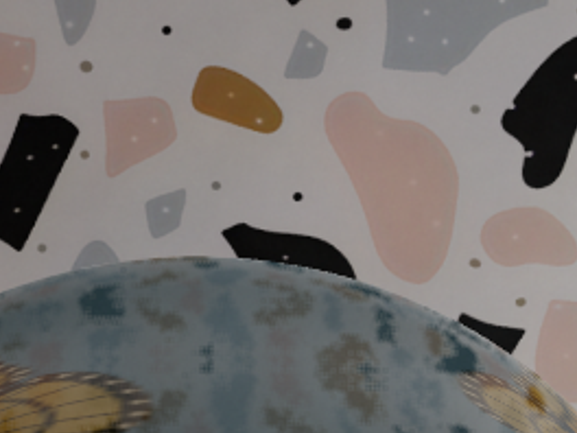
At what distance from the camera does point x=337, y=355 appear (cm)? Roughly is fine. 11 cm.
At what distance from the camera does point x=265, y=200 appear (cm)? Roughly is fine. 65 cm.
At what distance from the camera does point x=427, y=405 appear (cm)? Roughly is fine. 10 cm.
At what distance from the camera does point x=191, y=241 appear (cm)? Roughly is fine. 66 cm.
